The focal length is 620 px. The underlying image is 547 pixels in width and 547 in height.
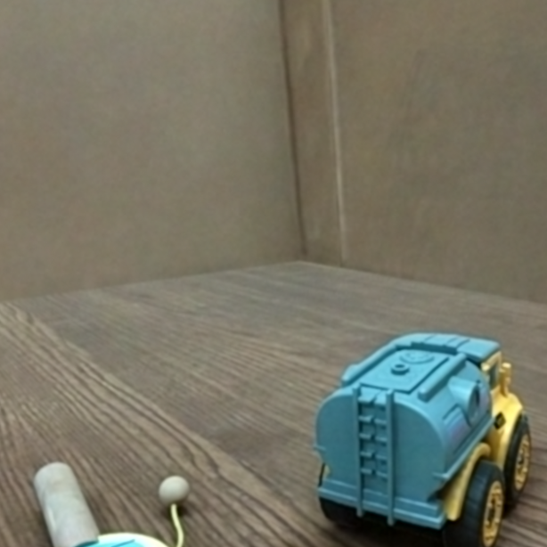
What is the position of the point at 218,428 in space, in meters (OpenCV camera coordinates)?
(-0.029, 0.084, 0.334)

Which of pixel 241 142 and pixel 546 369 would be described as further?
pixel 241 142

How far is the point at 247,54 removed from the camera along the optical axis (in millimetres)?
815

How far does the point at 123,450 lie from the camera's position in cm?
31.6

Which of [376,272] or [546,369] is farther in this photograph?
[376,272]

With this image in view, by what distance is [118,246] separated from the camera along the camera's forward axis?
29.98 inches

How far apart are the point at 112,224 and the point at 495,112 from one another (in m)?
0.445

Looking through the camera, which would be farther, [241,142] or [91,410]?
[241,142]

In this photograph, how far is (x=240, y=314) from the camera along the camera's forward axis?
58.6cm

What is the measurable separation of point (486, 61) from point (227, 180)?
36.2 centimetres

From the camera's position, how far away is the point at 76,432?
34.3 centimetres

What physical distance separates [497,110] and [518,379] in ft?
0.981

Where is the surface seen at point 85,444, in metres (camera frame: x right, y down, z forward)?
(-0.097, 0.090, 0.326)

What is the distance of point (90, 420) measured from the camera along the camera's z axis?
0.359 m

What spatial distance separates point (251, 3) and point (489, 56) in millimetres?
360

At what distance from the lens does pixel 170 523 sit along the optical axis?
0.246m

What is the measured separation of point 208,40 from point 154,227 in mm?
238

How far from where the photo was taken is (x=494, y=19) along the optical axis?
0.558 metres

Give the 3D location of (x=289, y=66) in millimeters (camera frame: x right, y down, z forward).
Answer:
(23, -266, 825)

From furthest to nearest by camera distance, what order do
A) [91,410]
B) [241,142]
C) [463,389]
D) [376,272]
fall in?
[241,142]
[376,272]
[91,410]
[463,389]

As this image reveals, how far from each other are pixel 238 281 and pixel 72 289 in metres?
0.189

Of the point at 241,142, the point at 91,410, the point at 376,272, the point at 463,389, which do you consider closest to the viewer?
the point at 463,389

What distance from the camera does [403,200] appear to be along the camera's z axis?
0.686 meters
